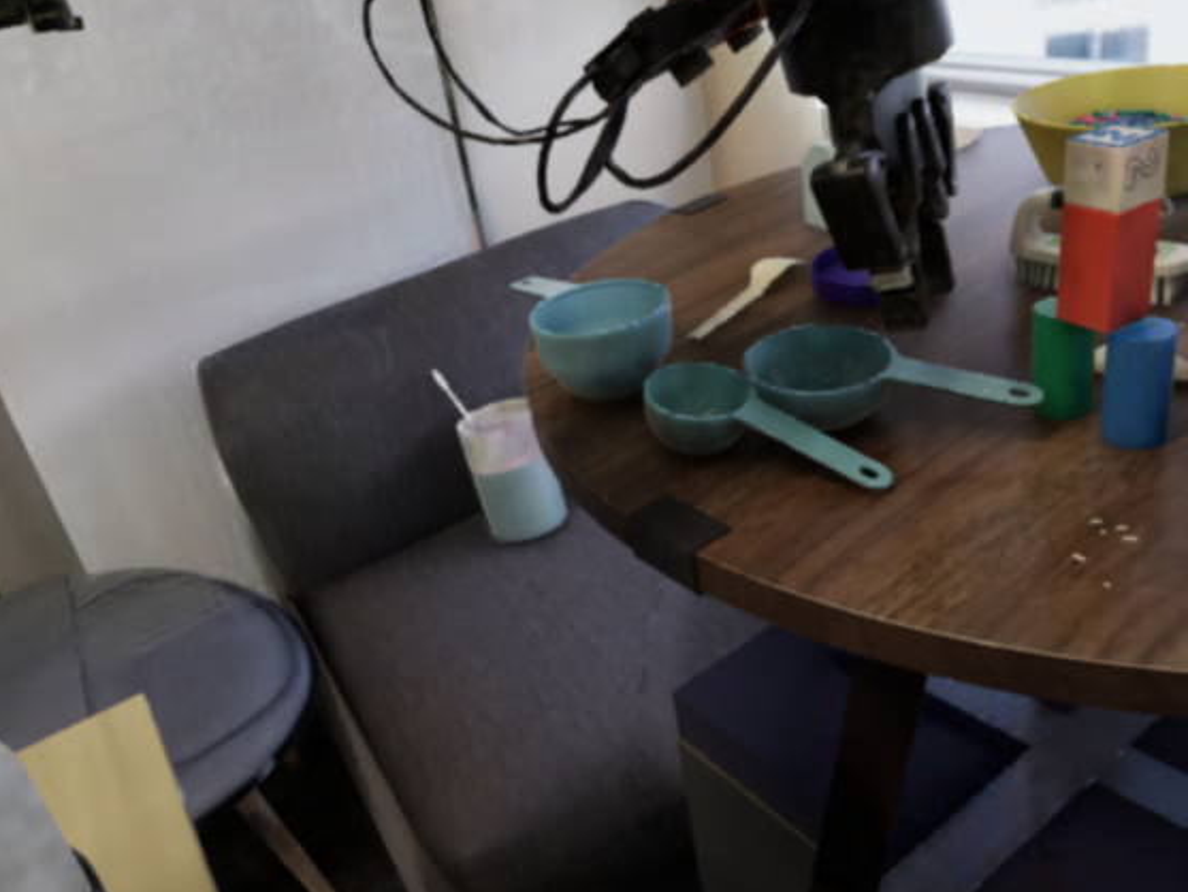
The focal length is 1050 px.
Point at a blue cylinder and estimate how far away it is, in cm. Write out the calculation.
Position in the image: (1133, 421)
Opposite edges: (1130, 449), (1144, 318)
Apparent size = √((1144 − 1130)² + (449 − 318)²) = 132 px
Actual size ≈ 6.5 cm
Distance = focal length × actual size / apparent size = 1050 × 6.5 / 132 = 51.7 cm
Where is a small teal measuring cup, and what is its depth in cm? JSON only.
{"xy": [713, 421], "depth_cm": 56.6}
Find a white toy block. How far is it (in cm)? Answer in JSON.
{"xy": [1114, 186], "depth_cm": 47.3}
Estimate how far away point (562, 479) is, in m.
0.639
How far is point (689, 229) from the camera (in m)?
0.937
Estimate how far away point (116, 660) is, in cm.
164.1
